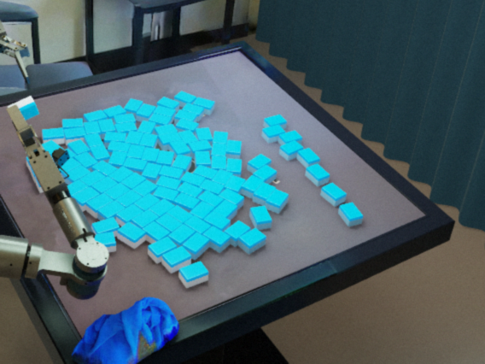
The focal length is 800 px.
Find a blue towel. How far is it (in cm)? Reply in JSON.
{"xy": [143, 328], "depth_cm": 149.5}
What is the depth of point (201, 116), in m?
2.155
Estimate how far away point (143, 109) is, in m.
2.115
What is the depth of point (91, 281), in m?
1.427
